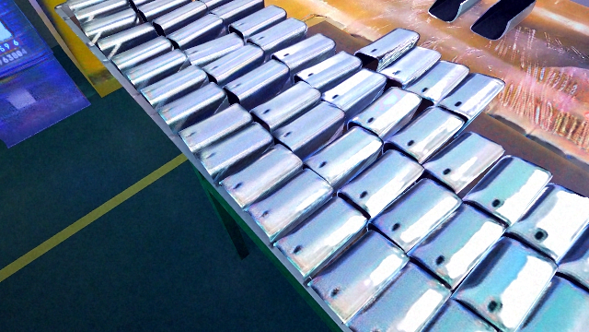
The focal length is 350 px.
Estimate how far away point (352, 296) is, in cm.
23.1
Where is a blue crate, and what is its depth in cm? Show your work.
Position in the image: (33, 94)
Endpoints: (18, 69), (48, 127)
Size in the image = √((48 − 18)² + (127 − 69)²) = 65 px
Physical size ≈ 26.5 cm
Distance = focal length × physical size / size in the image = 350 × 26.5 / 65 = 142.7 cm
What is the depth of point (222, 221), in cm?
87.4
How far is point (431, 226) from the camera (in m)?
0.26
